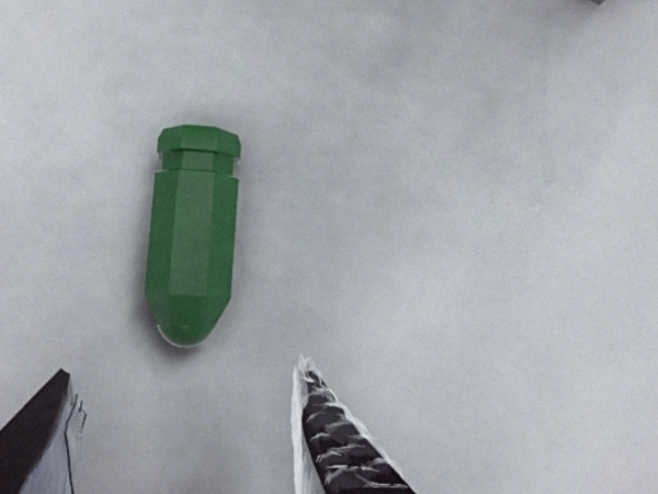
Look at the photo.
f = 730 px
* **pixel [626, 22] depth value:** 178 mm
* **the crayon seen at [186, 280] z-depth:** 138 mm
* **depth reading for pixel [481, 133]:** 169 mm
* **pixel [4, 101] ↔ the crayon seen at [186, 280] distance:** 59 mm
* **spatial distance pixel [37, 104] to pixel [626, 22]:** 139 mm
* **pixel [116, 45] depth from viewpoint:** 157 mm
